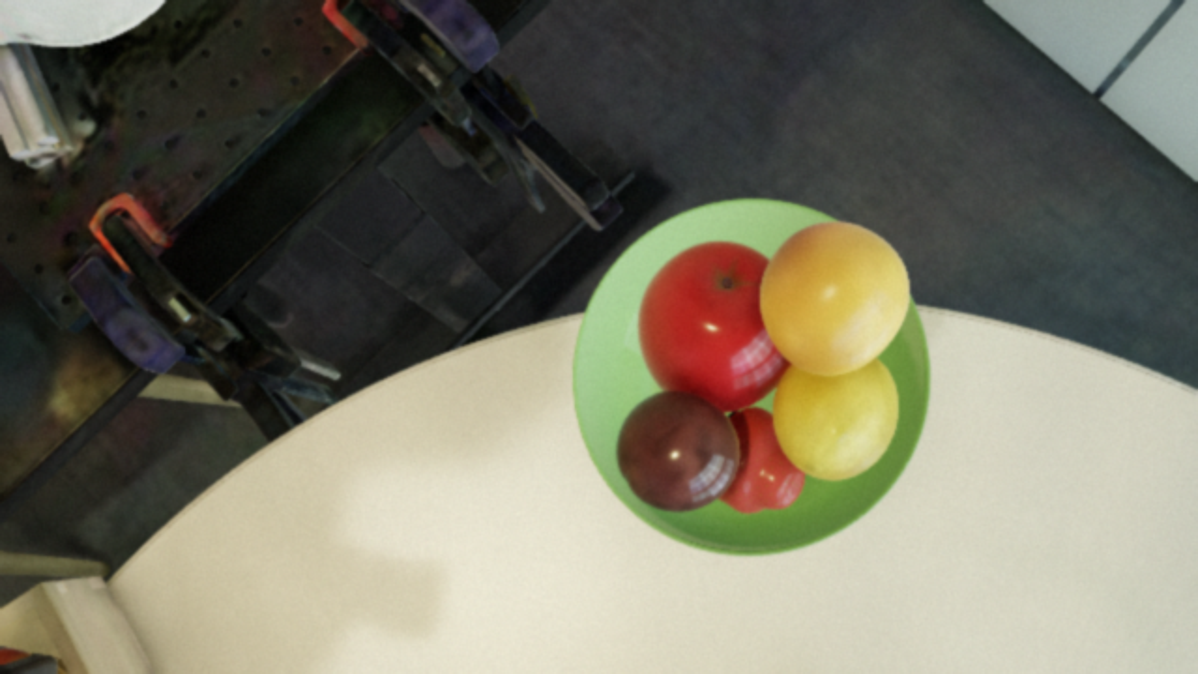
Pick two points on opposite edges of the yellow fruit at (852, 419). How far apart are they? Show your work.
Real size ≈ 5.4 cm
Edges: (773, 426), (898, 415)
Apparent size = sqrt((898 - 773)^2 + (426 - 415)^2) = 125 px
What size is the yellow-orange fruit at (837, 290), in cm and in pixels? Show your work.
Real size ≈ 6.1 cm
Edges: (778, 350), (887, 242)
Apparent size = sqrt((887 - 778)^2 + (350 - 242)^2) = 153 px
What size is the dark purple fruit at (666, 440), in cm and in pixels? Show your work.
Real size ≈ 5.3 cm
Edges: (633, 408), (720, 494)
Apparent size = sqrt((720 - 633)^2 + (494 - 408)^2) = 122 px
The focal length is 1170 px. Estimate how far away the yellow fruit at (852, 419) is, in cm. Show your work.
Distance = focal length * real size / apparent size = 1170 * 5.4 / 125 = 50.5 cm
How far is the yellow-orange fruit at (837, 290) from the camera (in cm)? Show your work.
Distance = focal length * real size / apparent size = 1170 * 6.1 / 153 = 46.6 cm
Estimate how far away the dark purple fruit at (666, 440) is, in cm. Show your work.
Distance = focal length * real size / apparent size = 1170 * 5.3 / 122 = 50.8 cm
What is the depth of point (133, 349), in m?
0.611
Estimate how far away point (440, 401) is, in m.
0.602
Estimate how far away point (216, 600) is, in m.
0.600
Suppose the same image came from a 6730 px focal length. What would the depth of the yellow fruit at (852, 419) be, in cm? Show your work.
Distance = focal length * real size / apparent size = 6730 * 5.4 / 125 = 290.7 cm
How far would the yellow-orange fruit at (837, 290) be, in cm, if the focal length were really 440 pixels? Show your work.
Distance = focal length * real size / apparent size = 440 * 6.1 / 153 = 17.5 cm
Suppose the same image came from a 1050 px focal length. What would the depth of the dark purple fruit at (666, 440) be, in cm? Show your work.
Distance = focal length * real size / apparent size = 1050 * 5.3 / 122 = 45.6 cm
